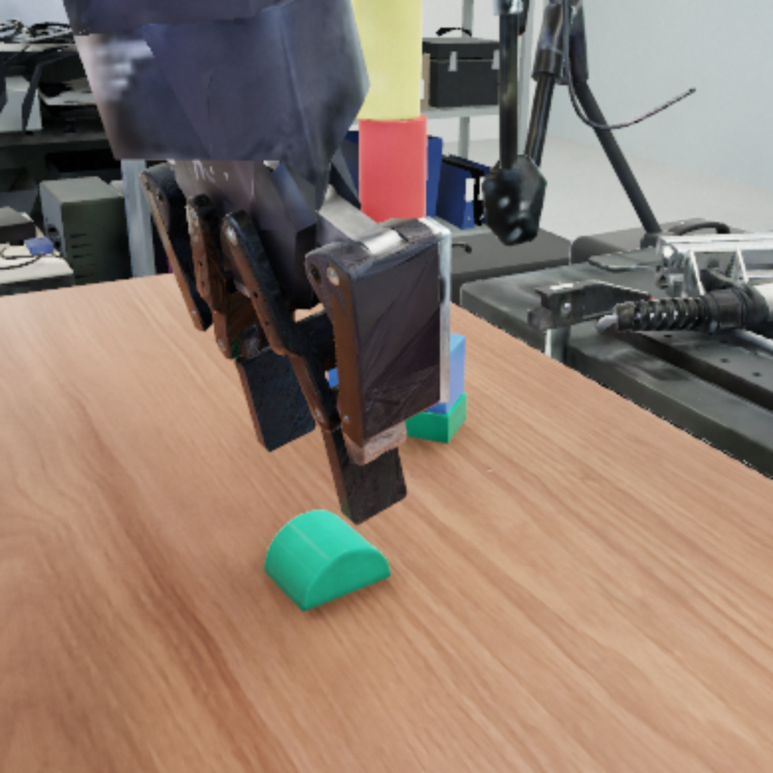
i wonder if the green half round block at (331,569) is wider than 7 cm no
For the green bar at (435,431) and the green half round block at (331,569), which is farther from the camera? green bar
